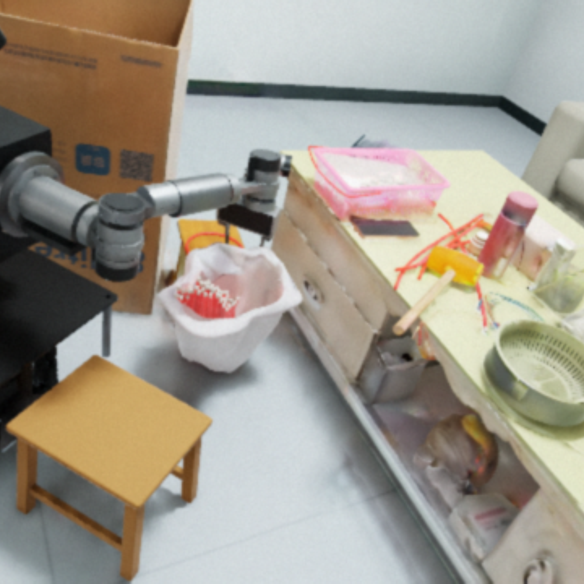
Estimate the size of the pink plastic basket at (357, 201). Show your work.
Actual span ≈ 33.5 cm
Edges: (315, 183), (444, 188)
Span in the image = √((444 − 315)² + (188 − 183)²) = 129 px
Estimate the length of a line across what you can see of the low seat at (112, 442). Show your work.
Actual span ≈ 30.4 cm
Edges: (65, 517), (150, 384)
Span in the image = √((150 − 65)² + (517 − 384)²) = 158 px
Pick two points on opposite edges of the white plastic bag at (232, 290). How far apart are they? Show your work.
Actual span ≈ 35.7 cm
Edges: (178, 347), (272, 250)
Span in the image = √((272 − 178)² + (347 − 250)²) = 135 px
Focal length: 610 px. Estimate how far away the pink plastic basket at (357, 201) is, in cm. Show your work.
Distance = focal length × actual span ÷ span in the image = 610 × 33.5 ÷ 129 = 158.4 cm
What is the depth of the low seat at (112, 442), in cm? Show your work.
Distance = focal length × actual span ÷ span in the image = 610 × 30.4 ÷ 158 = 117.4 cm
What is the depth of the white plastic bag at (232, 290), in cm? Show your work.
Distance = focal length × actual span ÷ span in the image = 610 × 35.7 ÷ 135 = 161.3 cm
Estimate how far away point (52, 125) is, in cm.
141.7
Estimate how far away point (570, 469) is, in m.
1.03
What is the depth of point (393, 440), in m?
1.47
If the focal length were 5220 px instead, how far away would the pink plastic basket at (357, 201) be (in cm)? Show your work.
Distance = focal length × actual span ÷ span in the image = 5220 × 33.5 ÷ 129 = 1355.6 cm
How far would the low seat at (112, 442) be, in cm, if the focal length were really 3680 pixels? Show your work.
Distance = focal length × actual span ÷ span in the image = 3680 × 30.4 ÷ 158 = 708.1 cm
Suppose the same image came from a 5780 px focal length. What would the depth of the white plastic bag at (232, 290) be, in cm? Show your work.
Distance = focal length × actual span ÷ span in the image = 5780 × 35.7 ÷ 135 = 1528.5 cm
